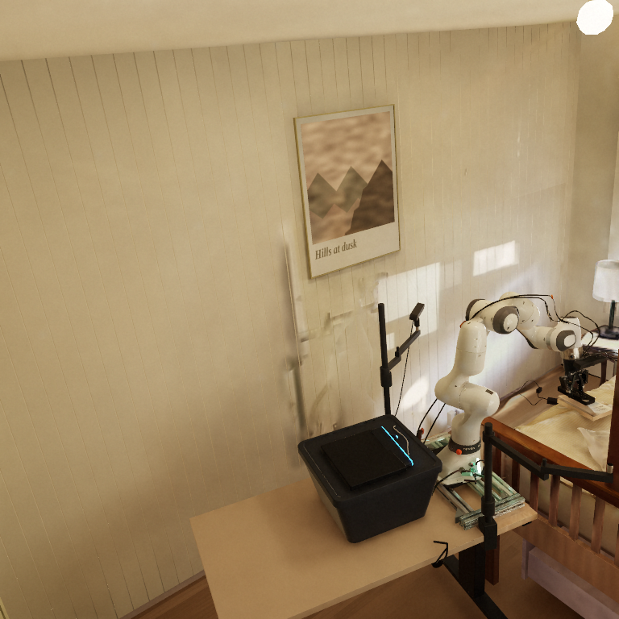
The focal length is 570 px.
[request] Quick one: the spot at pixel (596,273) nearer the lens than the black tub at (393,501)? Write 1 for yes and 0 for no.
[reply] 0
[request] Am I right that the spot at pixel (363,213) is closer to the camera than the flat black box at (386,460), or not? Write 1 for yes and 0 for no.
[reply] 0
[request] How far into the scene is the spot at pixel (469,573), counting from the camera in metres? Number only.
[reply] 2.55
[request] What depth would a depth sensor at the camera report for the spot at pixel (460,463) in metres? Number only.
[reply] 2.24
